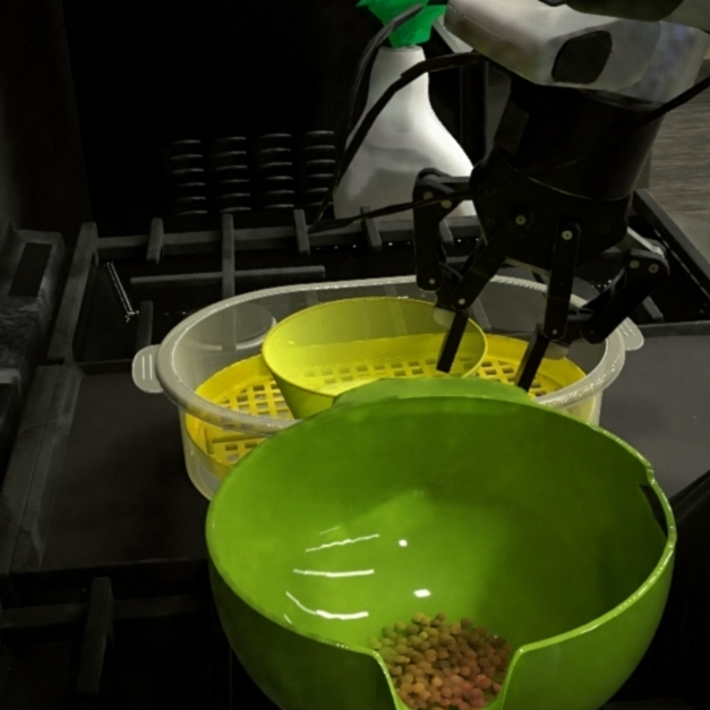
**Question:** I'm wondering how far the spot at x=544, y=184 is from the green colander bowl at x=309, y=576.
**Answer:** Just about 0.217 meters.

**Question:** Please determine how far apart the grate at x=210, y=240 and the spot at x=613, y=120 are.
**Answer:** Estimated: 0.518 meters.

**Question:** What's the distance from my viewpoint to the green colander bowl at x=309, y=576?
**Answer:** About 0.580 meters from the camera.

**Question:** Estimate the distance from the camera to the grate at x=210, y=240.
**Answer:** It's 1.058 meters away.

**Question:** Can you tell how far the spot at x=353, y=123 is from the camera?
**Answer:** 1.171 meters.

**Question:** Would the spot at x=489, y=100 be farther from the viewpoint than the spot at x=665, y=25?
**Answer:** Yes.

